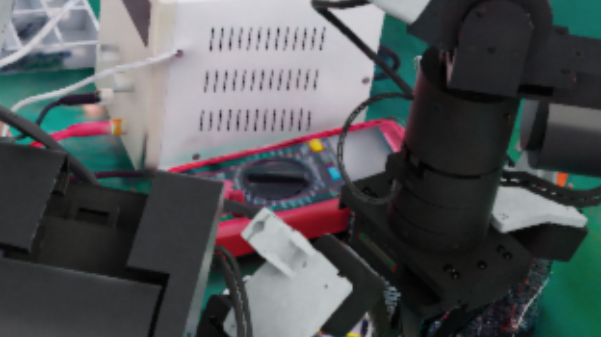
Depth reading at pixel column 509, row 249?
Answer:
roughly 43 in
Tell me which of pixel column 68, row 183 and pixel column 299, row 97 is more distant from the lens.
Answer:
pixel column 299, row 97
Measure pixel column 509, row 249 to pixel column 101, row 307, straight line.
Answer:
roughly 17 in
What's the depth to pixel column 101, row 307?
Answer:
roughly 27 in
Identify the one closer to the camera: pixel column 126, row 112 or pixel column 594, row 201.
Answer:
pixel column 594, row 201
